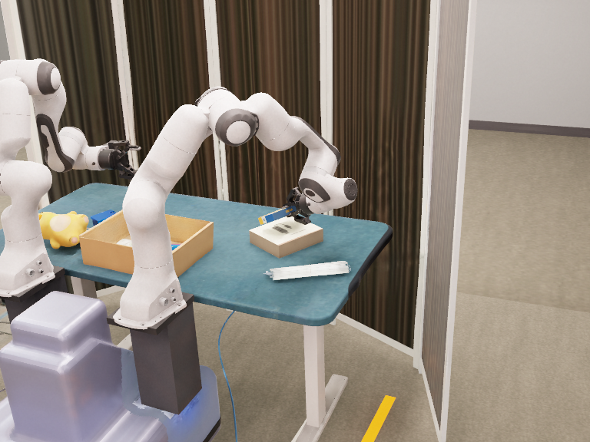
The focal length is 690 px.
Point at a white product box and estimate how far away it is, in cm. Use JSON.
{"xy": [291, 233], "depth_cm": 238.6}
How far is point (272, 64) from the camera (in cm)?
286.0
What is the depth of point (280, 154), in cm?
301.5
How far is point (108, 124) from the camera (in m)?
3.229
